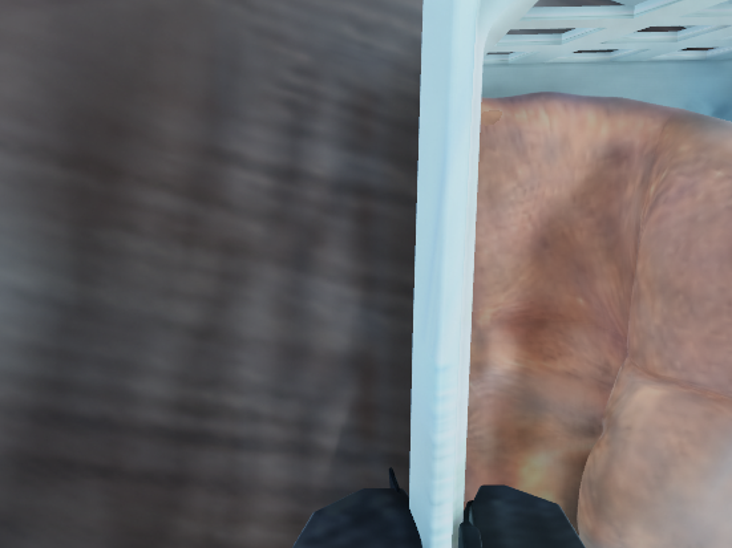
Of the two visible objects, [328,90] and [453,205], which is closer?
[453,205]

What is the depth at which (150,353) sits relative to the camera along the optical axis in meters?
0.151

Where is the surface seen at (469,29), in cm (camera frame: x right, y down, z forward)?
(0.8, -1.9, 6.8)

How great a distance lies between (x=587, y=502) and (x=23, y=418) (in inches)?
3.63

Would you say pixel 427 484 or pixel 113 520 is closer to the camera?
pixel 427 484

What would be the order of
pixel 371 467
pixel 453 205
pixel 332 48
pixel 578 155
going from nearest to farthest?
1. pixel 453 205
2. pixel 578 155
3. pixel 332 48
4. pixel 371 467

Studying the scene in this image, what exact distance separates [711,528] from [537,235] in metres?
0.046

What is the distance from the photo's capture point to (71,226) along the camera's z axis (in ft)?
0.464

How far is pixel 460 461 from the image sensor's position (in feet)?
0.304

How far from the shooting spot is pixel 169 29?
136 mm

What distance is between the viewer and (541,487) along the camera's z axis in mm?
139

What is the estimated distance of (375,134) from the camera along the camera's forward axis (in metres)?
0.150

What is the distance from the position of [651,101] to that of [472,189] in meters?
0.073

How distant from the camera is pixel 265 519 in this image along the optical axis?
0.546 ft

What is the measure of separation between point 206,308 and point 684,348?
0.255 feet

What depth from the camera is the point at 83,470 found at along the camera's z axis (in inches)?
6.08

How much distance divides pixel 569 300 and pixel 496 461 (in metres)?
0.028

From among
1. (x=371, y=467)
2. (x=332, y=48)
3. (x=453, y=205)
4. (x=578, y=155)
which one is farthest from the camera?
(x=371, y=467)

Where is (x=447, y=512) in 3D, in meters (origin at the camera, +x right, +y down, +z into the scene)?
(0.007, 0.022, 0.082)

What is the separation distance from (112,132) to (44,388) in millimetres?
45

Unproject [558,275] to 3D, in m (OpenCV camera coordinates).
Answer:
(0.029, 0.000, 0.133)

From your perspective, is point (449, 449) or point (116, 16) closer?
point (449, 449)

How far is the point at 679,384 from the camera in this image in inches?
4.60
